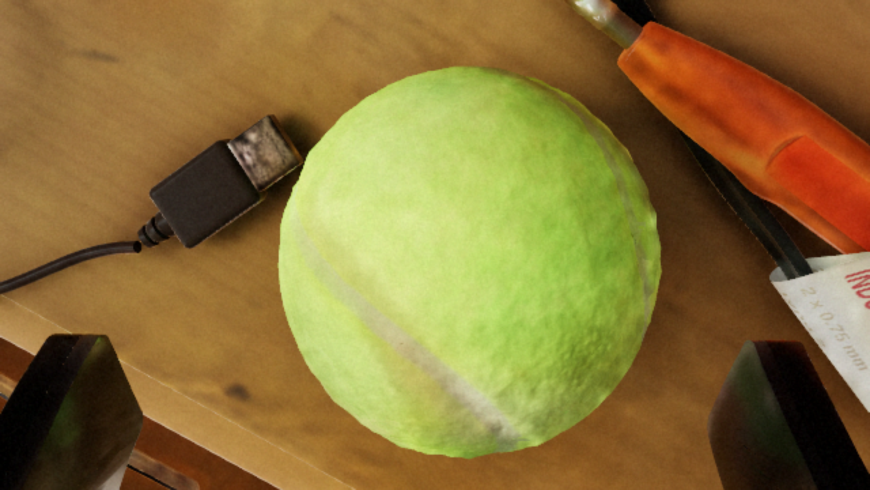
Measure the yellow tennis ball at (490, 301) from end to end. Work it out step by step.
Actual size ≈ 5.5 cm
Opposite edges: (378, 91), (560, 432)
Apparent size = √((560 − 378)² + (432 − 91)²) = 387 px
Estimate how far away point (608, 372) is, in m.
0.098
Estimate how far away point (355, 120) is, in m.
0.100
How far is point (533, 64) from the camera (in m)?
0.141
